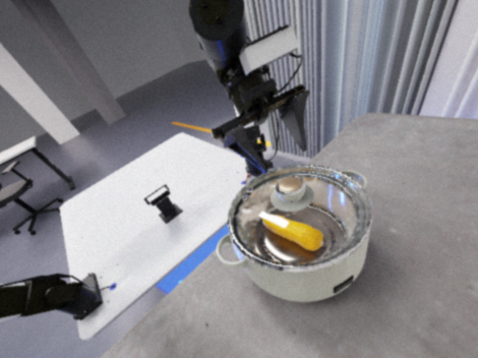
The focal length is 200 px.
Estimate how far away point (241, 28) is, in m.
0.227
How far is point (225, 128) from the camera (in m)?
0.276
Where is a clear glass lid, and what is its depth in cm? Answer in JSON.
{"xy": [264, 217], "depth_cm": 32.0}
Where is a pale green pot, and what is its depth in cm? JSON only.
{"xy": [279, 287], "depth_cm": 31.6}
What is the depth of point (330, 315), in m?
0.337
